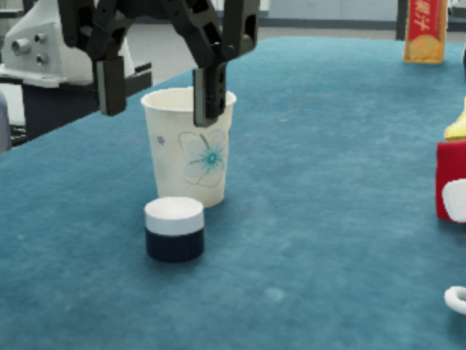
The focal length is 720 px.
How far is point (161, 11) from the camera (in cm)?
43.6
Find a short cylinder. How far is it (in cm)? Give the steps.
Location: (167, 247)
Edges: (145, 246), (205, 241)
Apparent size = √((205 − 145)² + (246 − 241)²) = 60 px
Physical size ≈ 4.1 cm
Distance from the camera = focal length × physical size ÷ apparent size = 720 × 4.1 ÷ 60 = 49.2 cm
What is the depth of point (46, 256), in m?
0.51
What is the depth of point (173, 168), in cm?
56.3
